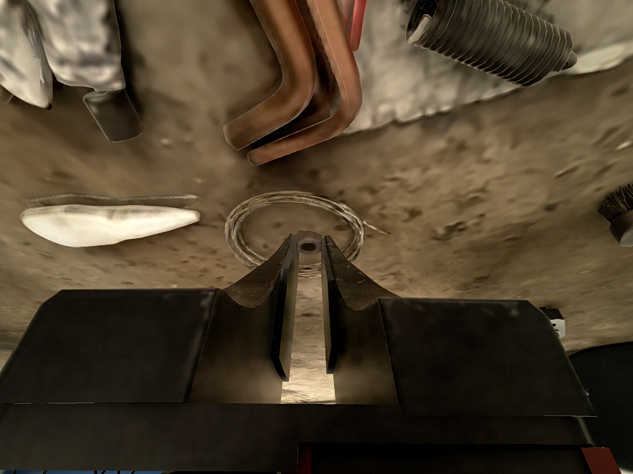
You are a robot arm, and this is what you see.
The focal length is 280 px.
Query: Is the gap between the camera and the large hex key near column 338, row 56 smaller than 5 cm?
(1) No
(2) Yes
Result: 1
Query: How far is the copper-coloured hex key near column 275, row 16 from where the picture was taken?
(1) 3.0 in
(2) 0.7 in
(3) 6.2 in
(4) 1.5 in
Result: 1
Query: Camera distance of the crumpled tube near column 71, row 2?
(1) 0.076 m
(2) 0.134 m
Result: 1
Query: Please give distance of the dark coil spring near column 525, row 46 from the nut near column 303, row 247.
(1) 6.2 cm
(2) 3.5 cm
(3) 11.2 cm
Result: 3
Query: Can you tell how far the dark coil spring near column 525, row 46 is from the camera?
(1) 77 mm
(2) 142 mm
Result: 1
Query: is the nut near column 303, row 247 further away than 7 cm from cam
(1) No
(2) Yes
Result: 2
